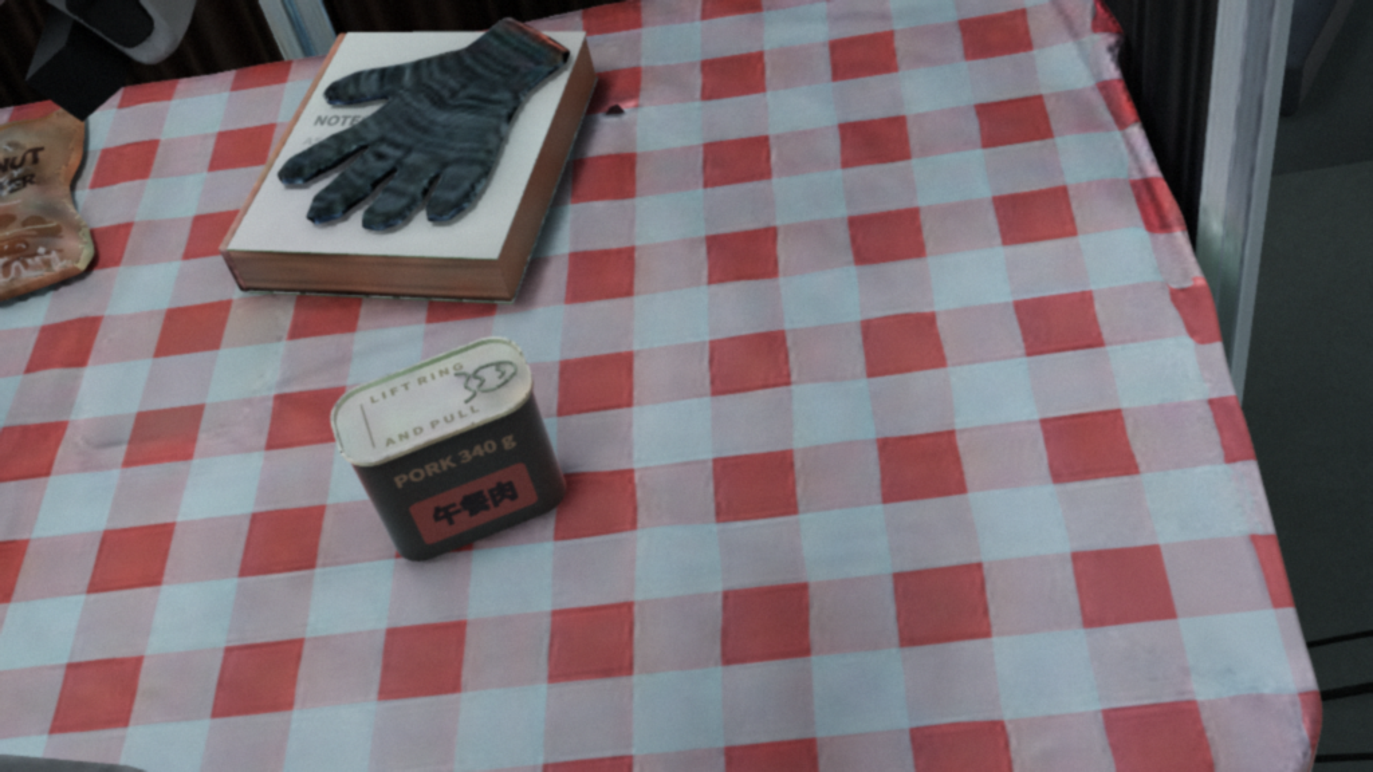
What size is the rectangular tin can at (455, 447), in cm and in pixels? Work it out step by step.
Real size ≈ 8.9 cm
Opposite edges: (362, 484), (541, 415)
Size in the image = sqrt((541 - 362)^2 + (484 - 415)^2) = 192 px
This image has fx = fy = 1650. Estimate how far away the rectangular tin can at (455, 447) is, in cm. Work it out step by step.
Depth = focal length * real size / size in the image = 1650 * 8.9 / 192 = 76.5 cm
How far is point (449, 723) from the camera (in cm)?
75.2
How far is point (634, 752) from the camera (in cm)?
72.6
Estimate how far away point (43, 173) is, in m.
1.058
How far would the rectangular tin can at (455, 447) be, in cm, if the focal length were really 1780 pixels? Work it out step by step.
Depth = focal length * real size / size in the image = 1780 * 8.9 / 192 = 82.5 cm
